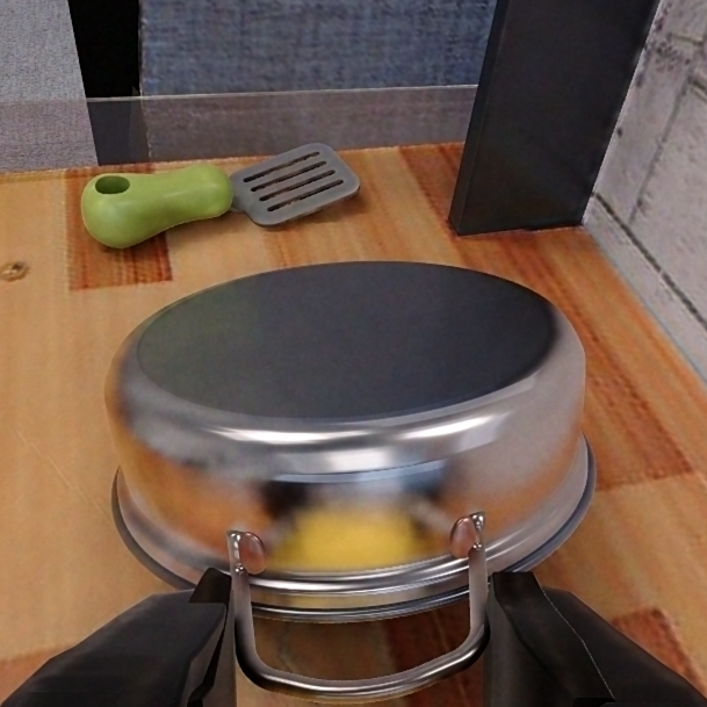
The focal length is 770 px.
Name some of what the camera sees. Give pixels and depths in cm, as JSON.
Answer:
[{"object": "silver metal pot", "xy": [355, 387], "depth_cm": 12.5}, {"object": "spatula", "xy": [109, 203], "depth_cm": 23.0}]

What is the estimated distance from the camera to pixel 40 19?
5.232 ft

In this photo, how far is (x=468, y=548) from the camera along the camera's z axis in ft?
0.394

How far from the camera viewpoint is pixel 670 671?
8.2cm

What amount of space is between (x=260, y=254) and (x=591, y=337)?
10.5 cm

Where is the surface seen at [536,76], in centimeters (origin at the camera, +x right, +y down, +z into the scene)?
(5.3, -8.0, 22.4)

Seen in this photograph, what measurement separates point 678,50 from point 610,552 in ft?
0.452

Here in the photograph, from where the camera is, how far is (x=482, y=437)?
0.116 m

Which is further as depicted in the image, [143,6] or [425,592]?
[143,6]

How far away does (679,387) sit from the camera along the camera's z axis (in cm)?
21.7

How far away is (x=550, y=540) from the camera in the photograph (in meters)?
0.130

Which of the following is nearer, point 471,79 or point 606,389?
point 606,389

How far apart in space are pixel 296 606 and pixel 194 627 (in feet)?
0.102

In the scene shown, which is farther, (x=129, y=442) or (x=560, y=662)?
(x=129, y=442)

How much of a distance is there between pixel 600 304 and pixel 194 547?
161 millimetres

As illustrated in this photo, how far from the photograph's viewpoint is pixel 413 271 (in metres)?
0.180

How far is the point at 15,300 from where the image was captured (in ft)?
0.730

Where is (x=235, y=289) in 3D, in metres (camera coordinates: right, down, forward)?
(-0.027, -0.014, 0.175)
